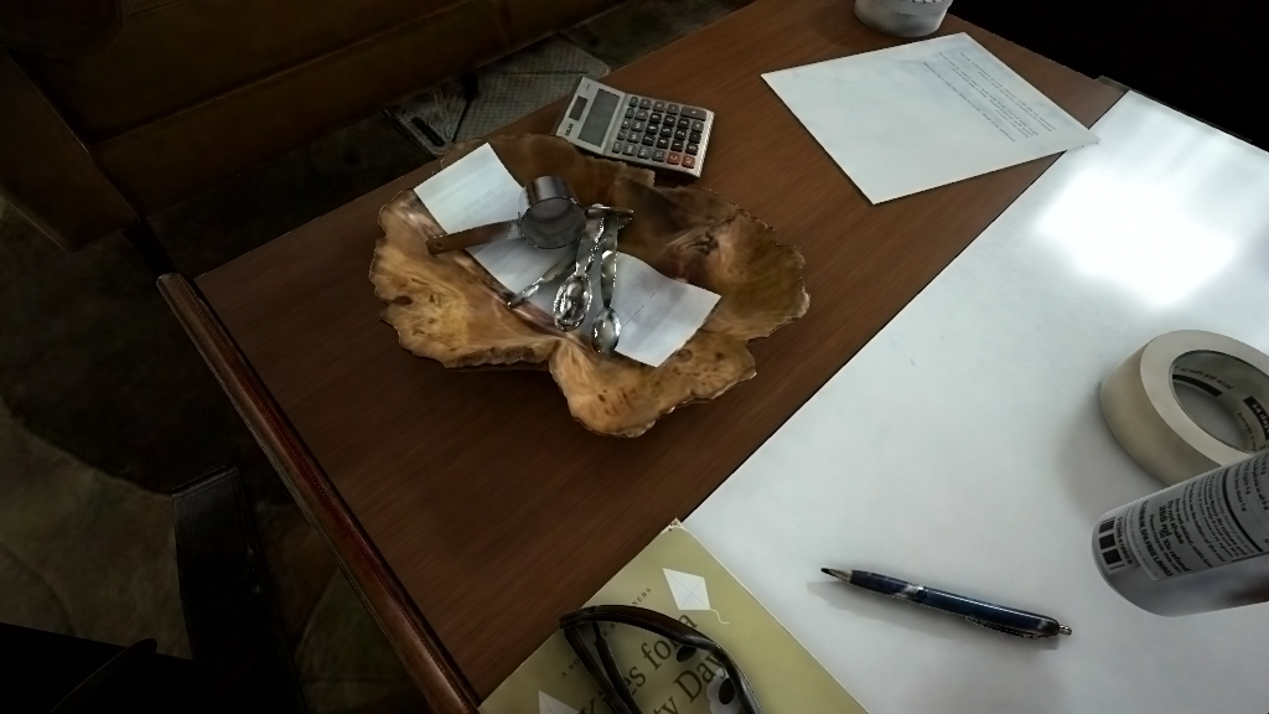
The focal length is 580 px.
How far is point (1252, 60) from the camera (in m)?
0.839
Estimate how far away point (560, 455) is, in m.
0.389
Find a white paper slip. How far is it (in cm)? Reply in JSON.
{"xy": [632, 290], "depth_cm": 43.8}
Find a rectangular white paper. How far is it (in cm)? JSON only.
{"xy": [892, 136], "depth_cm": 58.4}
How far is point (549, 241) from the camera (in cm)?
47.0
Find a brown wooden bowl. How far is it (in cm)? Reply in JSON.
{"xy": [415, 290], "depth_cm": 39.9}
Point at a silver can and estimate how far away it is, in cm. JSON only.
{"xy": [1220, 523], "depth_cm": 25.0}
